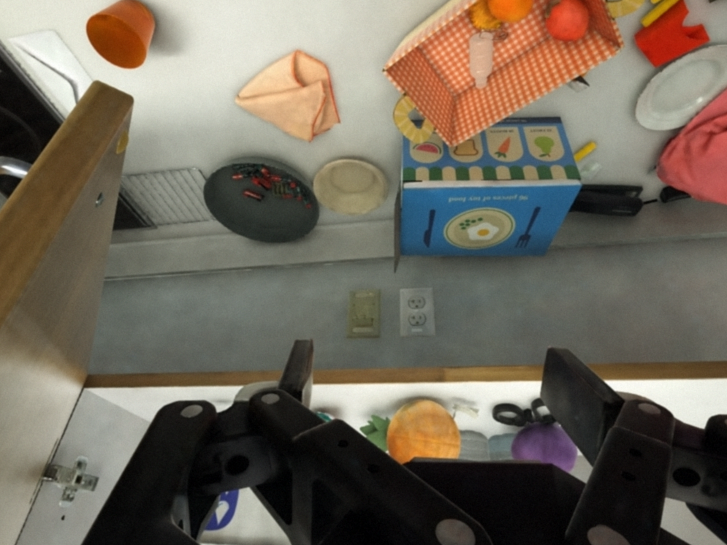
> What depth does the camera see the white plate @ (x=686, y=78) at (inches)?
27.2 inches
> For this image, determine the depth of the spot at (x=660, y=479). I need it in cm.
8.1 centimetres
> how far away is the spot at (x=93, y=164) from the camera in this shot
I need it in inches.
7.1 inches
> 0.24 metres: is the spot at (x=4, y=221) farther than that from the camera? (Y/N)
N
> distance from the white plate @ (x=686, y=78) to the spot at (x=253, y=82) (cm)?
71.1 centimetres
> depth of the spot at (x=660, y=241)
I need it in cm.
87.6 centimetres
